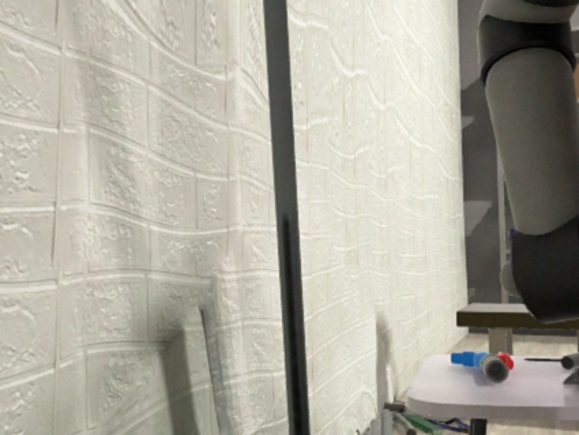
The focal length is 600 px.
- If you stretched a string from the dark gray pipe at x=297, y=405 straight to the surface at x=551, y=213, how long would it be?
- around 501 millimetres
- Say which is more distant from the camera: the dark gray pipe at x=297, y=405 or the surface at x=508, y=122.
- the dark gray pipe at x=297, y=405
- What is the depth separation between the surface at x=512, y=172 and the surface at x=286, y=232, the farther of the two?
- around 300 millimetres
- I want to know how far the surface at x=282, y=78 is from the camera.
- around 795 millimetres
- Where along the depth axis is the surface at x=551, y=213, counting from the camera?
- around 493 millimetres
